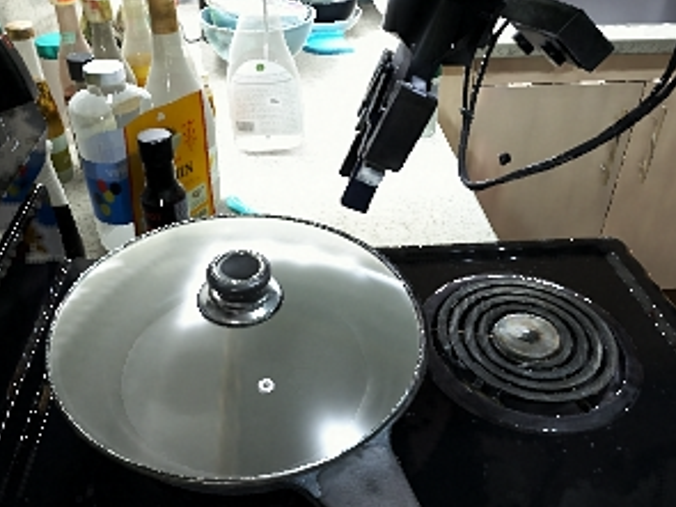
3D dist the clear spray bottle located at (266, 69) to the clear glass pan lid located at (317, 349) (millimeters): 559
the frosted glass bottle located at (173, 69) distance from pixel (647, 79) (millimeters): 1196
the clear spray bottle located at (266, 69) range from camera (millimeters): 879
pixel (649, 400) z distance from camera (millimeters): 517
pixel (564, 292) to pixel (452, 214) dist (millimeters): 237
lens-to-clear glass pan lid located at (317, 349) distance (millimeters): 427
